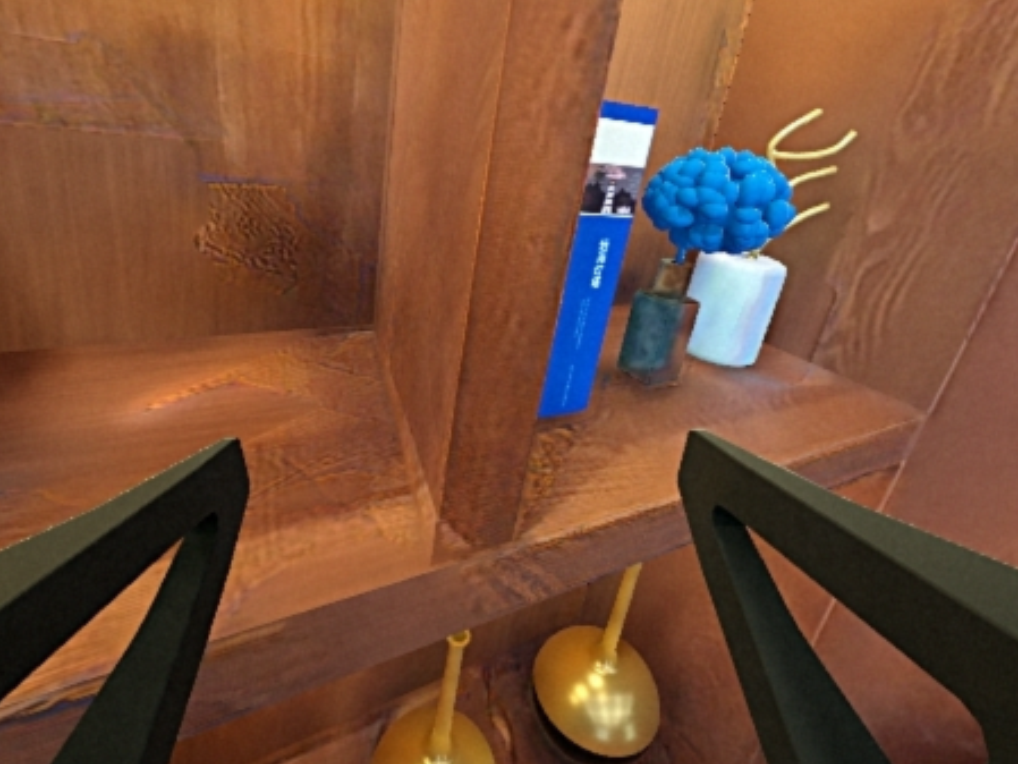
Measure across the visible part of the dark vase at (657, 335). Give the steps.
True span ≈ 10.5 cm
Opposite edges: (643, 385), (678, 263)
Apparent span = √((678 - 643)² + (385 - 263)²) = 127 px
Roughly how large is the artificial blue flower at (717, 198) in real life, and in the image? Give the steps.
True span ≈ 8.1 cm
Opposite edges: (689, 153), (750, 251)
Apparent span = √((750 - 689)² + (251 - 153)²) = 115 px
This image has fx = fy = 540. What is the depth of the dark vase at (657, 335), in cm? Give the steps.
Depth = focal length × true span / apparent span = 540 × 10.5 / 127 = 44.6 cm
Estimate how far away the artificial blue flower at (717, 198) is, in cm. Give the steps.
Depth = focal length × true span / apparent span = 540 × 8.1 / 115 = 38.0 cm
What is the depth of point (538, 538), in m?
0.274
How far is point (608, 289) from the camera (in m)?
0.368
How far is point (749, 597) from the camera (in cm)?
8.9
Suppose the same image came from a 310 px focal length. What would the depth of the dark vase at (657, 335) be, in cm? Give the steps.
Depth = focal length × true span / apparent span = 310 × 10.5 / 127 = 25.6 cm
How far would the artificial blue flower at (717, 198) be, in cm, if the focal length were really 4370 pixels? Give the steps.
Depth = focal length × true span / apparent span = 4370 × 8.1 / 115 = 307.8 cm
